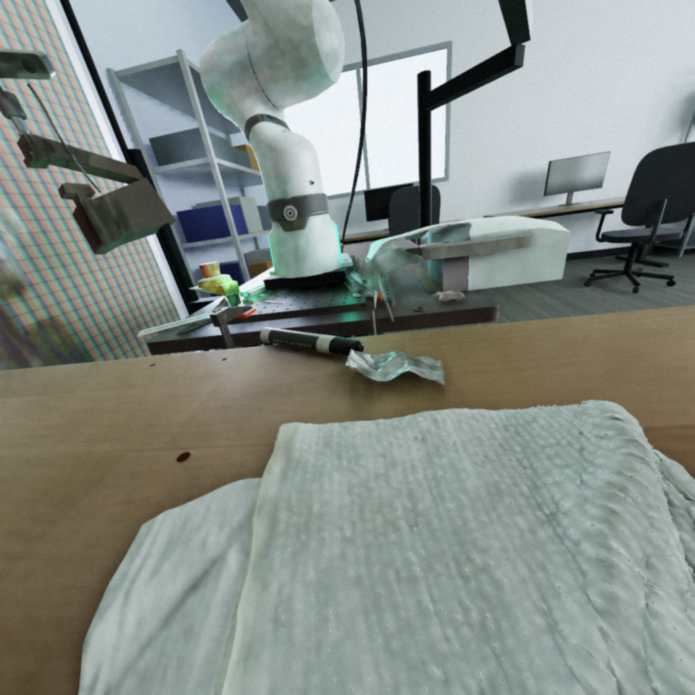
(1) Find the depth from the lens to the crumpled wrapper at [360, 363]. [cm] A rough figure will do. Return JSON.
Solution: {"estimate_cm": 21}
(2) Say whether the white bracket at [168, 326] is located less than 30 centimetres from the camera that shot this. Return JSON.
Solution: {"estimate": false}
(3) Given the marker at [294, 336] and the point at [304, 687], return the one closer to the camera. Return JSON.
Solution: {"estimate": "point at [304, 687]"}
